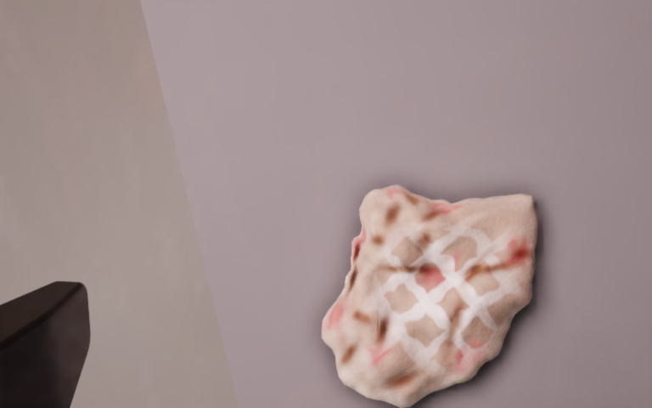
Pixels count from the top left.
Operator: Quick one: depth of the spot at pixel (x=169, y=91)? Tell me briefly.
Robot: Maybe 16 inches.
Operator: I'd like the distance from the camera to the spot at pixel (x=330, y=48). Tell me briefly.
Robot: Roughly 15 inches from the viewpoint.
Operator: please estimate depth for the spot at pixel (x=407, y=82)
Answer in a sentence.
Robot: It's roughly 15 inches from the lens.
Operator: If I drew a straight line from the spot at pixel (x=566, y=213) to the spot at pixel (x=645, y=357), how long would it be? Answer in a sentence.
Robot: I'd say 3 inches.
Operator: Estimate how far from the lens the spot at pixel (x=566, y=213) is. Tell me briefly.
Robot: 15 inches.
Operator: distance from the spot at pixel (x=169, y=91) to the spot at pixel (x=439, y=192)? Tell me briefly.
Robot: 6 inches or so.
Operator: From the camera, how far is the spot at pixel (x=645, y=357)? Answer in a sentence.
Robot: It's about 14 inches away.
Operator: What depth does the camera see the spot at pixel (x=439, y=192) at? Answer in a sentence.
Robot: The spot at pixel (x=439, y=192) sits about 15 inches away.
